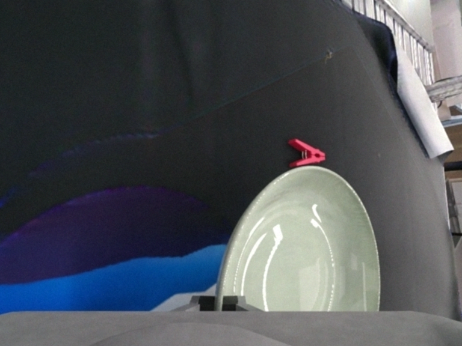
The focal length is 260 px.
Question: In which direction and by how much should the end effector translate sideways to align with the red clamp, in inches?
Answer: Right by 4.5 inches

Question: How far past the fingertips, in the pointing direction, is the red clamp, in inches?
Answer: 5.5 inches

